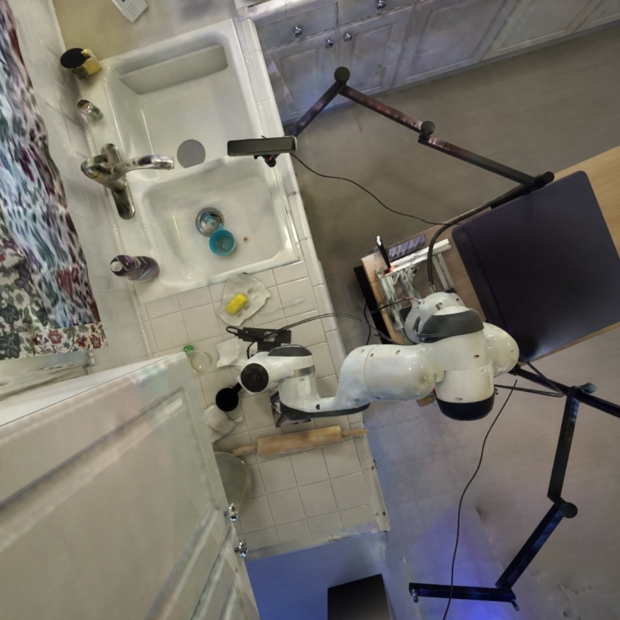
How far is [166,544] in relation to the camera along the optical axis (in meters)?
0.564

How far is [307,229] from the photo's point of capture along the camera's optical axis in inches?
50.63

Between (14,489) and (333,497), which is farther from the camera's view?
(333,497)

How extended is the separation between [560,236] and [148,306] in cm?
133.8

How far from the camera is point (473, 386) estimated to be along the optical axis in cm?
70.3

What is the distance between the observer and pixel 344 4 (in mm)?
1345

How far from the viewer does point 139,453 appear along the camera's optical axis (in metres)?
0.559

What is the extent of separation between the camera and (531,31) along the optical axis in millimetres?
1851

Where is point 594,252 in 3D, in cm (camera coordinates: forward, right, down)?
(120.5, 87.6, -17.8)

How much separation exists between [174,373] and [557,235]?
117.2 centimetres

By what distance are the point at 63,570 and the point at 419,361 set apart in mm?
562

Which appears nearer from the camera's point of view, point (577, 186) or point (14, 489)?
point (14, 489)

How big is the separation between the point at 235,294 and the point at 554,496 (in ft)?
3.591

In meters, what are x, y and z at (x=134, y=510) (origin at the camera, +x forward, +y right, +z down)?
(0.513, -0.230, 0.262)

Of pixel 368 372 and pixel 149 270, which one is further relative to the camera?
pixel 149 270

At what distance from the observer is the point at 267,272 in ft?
4.247

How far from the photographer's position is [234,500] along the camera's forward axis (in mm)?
1313
